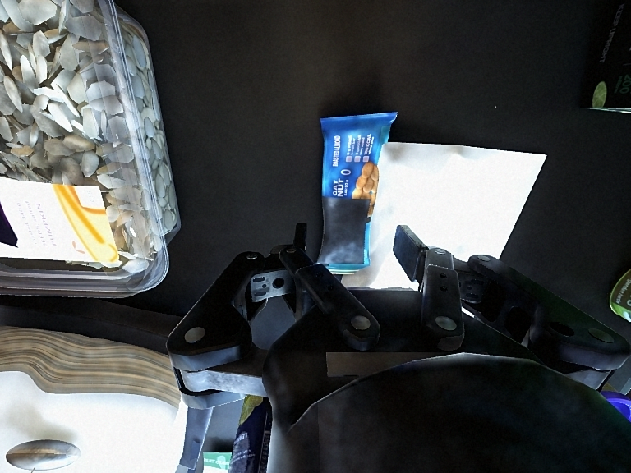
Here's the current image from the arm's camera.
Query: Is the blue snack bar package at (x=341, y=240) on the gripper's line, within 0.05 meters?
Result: Yes
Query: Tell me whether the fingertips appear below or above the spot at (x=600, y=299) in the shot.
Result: Above
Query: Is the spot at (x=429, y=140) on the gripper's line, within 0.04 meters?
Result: No
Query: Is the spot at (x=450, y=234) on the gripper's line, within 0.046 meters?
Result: No
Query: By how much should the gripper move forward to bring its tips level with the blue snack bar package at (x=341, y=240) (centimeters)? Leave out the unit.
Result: 3.5
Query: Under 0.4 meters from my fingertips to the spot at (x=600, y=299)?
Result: Yes
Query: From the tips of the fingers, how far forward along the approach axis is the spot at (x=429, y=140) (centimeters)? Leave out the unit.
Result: 4.8
